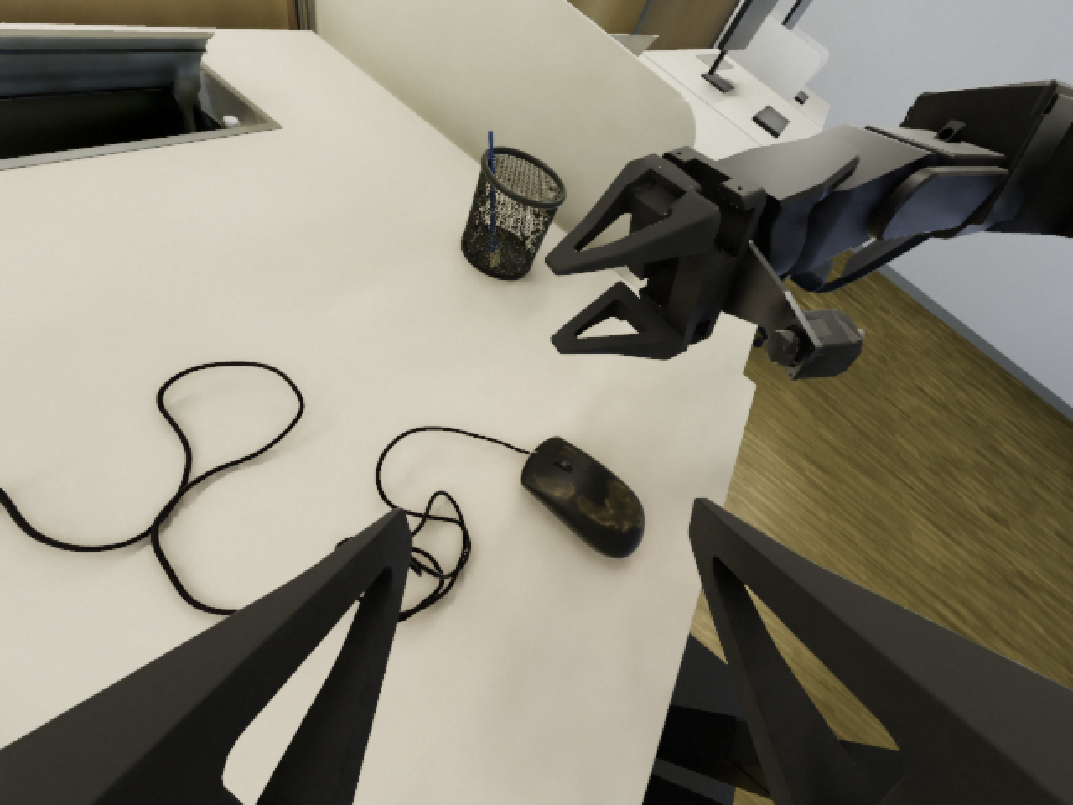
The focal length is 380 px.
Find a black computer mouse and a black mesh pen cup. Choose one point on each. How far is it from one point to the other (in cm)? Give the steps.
Black computer mouse: at (611, 525), depth ≈ 28.5 cm
Black mesh pen cup: at (471, 249), depth ≈ 40.7 cm
Offset across the image ≈ 28.4 cm
Depth offset = 40.7 − 28.5 = 12.2 cm
Straight-line distance = √(offset across the image² + depth offset²) = √(28.4² + 12.2²) = 30.9 cm
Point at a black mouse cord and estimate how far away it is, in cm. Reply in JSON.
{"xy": [32, 534], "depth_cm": 18.2}
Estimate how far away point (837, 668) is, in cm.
5.5
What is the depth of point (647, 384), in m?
0.429
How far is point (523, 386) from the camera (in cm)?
36.0
